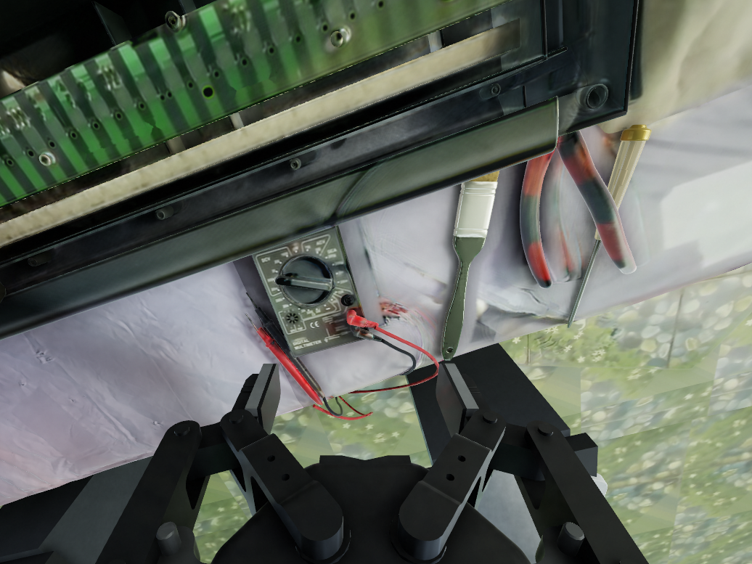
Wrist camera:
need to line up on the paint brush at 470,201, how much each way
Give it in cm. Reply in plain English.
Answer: That's 7.9cm to the right and 7.8cm up.
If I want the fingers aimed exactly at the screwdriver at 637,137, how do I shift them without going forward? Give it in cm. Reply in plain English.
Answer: Translate 17.5cm to the right and 11.6cm up.
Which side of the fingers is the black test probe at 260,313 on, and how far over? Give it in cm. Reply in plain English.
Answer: Best guess: 7.4cm to the left.
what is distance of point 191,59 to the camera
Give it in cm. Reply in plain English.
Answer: It's roughly 15.9cm from the lens.
